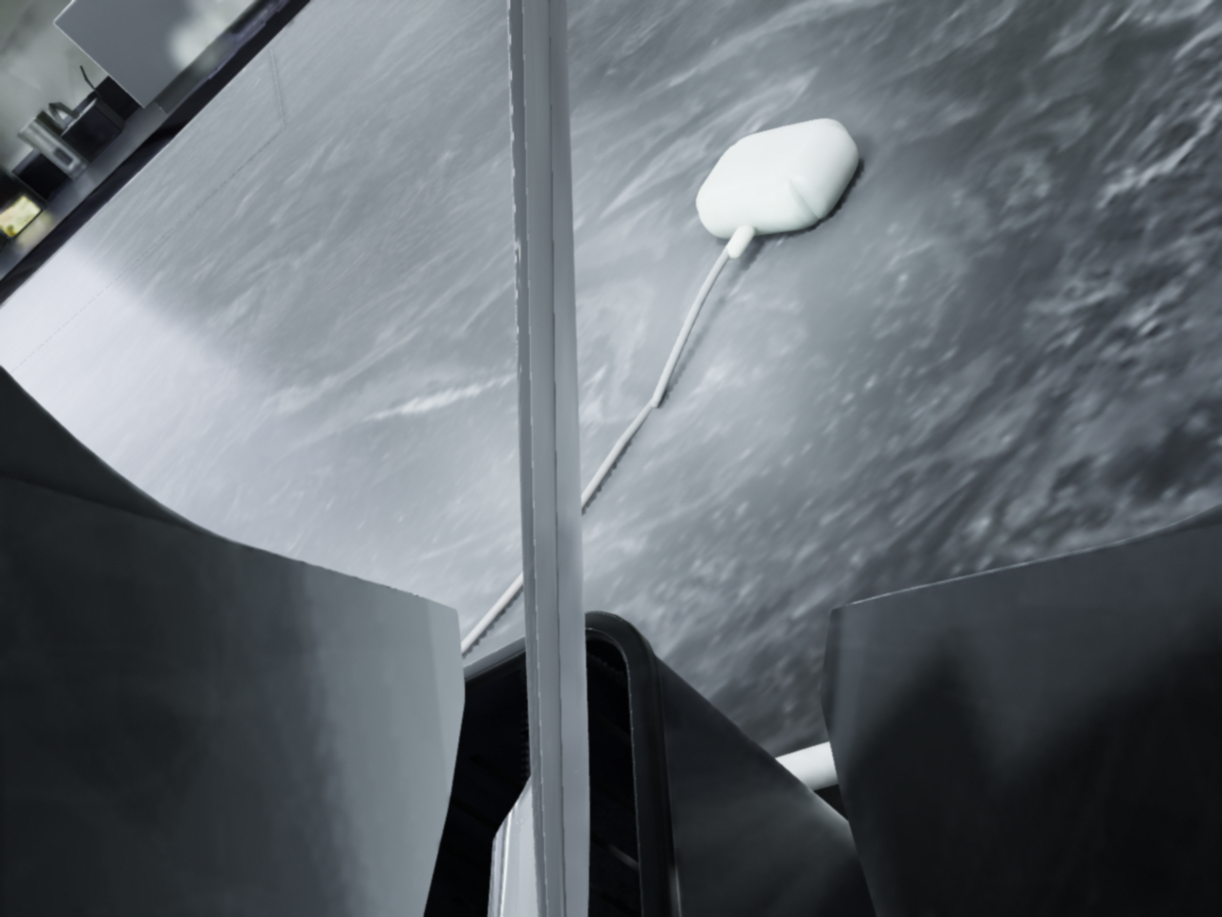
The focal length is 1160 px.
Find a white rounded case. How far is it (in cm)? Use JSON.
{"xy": [767, 167], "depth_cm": 39.4}
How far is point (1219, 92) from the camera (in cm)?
30.8
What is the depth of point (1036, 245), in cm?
31.7
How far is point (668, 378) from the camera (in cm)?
38.4
